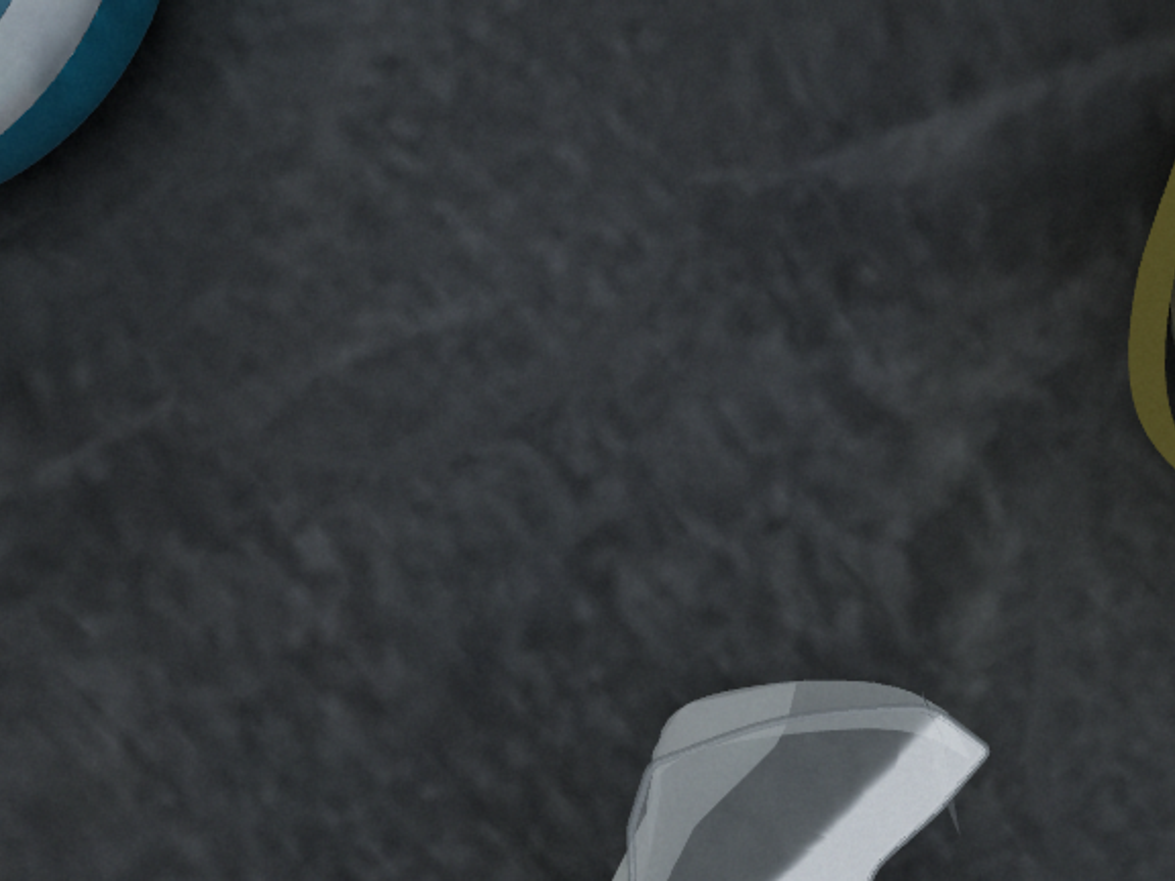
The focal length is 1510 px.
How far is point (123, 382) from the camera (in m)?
0.170
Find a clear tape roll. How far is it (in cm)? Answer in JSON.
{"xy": [772, 800], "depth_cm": 15.3}
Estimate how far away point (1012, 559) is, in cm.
17.4
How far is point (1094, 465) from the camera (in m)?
0.174
